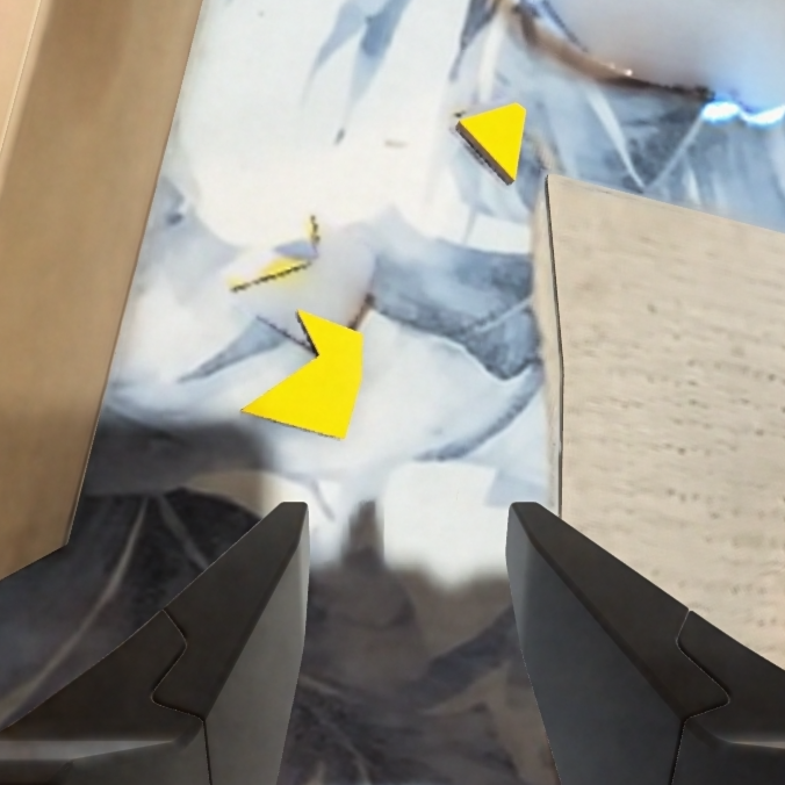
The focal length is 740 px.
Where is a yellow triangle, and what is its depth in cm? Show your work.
Pixel: (490, 127)
Edges: (483, 154), (525, 114)
Apparent size = sqrt((525 - 483)**2 + (154 - 114)**2) = 58 px
Physical size ~ 1.6 cm
Depth = focal length * physical size / apparent size = 740 * 1.6 / 58 = 20.4 cm
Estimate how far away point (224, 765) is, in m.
0.07
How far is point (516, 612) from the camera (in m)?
0.11
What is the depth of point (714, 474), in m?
0.20
